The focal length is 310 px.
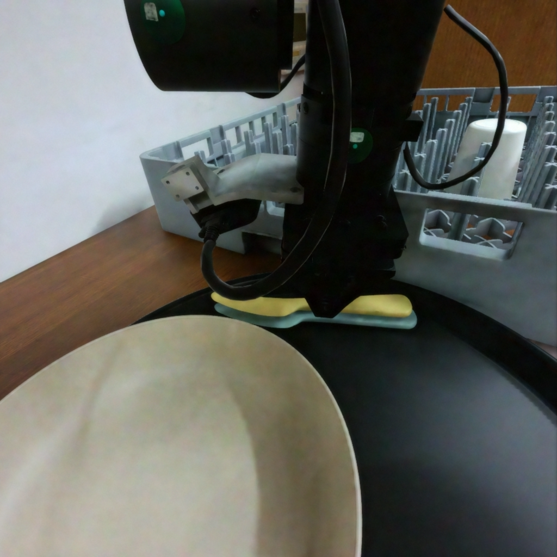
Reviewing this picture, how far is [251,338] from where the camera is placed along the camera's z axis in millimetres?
209

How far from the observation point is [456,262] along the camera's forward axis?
0.239 m

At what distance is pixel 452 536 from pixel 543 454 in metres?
0.073

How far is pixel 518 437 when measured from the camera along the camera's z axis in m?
0.181

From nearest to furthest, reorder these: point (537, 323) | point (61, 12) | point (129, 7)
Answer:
point (129, 7) → point (537, 323) → point (61, 12)

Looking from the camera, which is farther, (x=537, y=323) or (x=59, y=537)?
(x=537, y=323)

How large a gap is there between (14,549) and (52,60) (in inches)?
18.23

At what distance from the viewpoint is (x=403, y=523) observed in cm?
15.5

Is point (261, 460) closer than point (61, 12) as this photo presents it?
Yes

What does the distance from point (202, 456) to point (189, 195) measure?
15.5cm

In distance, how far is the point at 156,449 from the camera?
0.192 m

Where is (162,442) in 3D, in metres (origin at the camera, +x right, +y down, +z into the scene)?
(-0.073, 0.103, 0.195)

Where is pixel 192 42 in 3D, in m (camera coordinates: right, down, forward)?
(-0.034, -0.094, 0.124)

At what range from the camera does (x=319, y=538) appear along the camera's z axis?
0.470ft

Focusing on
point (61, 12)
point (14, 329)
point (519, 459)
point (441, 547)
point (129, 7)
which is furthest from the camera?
point (61, 12)

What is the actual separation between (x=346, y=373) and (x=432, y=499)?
84 millimetres

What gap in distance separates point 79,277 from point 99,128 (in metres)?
0.213

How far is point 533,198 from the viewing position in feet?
0.916

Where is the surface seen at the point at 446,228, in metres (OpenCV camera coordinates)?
(0.191, -0.057, 0.352)

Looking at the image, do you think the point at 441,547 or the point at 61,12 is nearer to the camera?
the point at 441,547

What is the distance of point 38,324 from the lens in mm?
309

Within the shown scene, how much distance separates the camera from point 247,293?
11.8 centimetres

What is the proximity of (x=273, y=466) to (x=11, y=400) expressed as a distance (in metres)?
0.156
